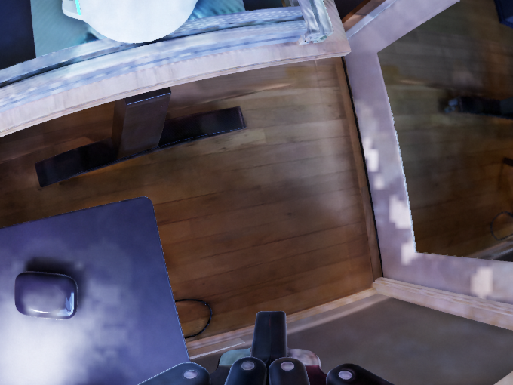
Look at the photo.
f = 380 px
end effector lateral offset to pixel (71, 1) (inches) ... left by 9.2
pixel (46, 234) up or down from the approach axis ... down
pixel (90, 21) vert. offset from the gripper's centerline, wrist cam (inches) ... up by 8.4
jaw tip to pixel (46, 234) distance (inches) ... 16.8
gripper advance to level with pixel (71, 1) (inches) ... 9.8
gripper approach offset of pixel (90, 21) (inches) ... 10.0
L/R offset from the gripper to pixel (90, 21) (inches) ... left by 8.2
